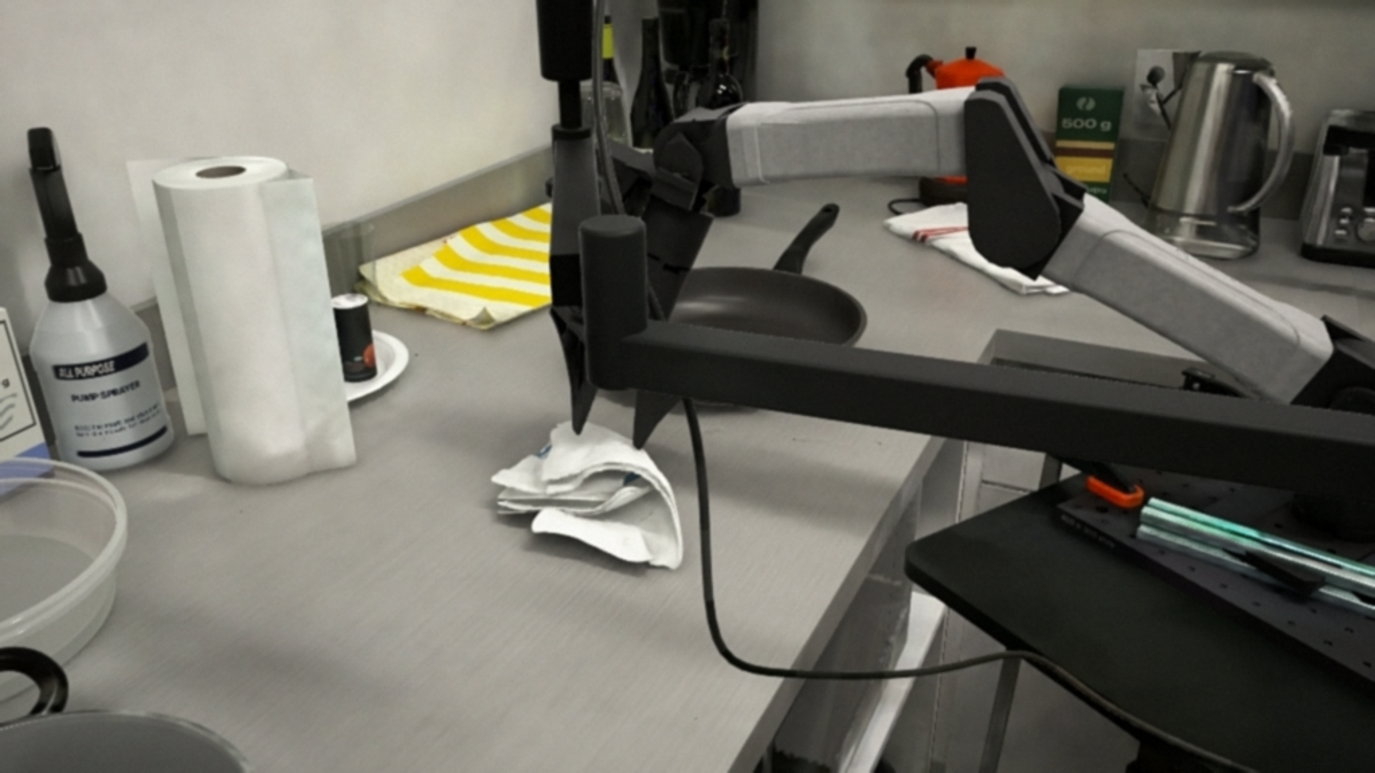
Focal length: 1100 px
For this image, determine the depth of the white cloth seen at (x=590, y=499). A rough figure will do. Answer: 92 cm
which one closer to camera, the spray bottle seen at (x=101, y=383) or the dark bottle seen at (x=715, y=89)? Answer: the spray bottle
I need the length of the paper towel roll seen at (x=250, y=283). A rough figure will do. Answer: 30 cm
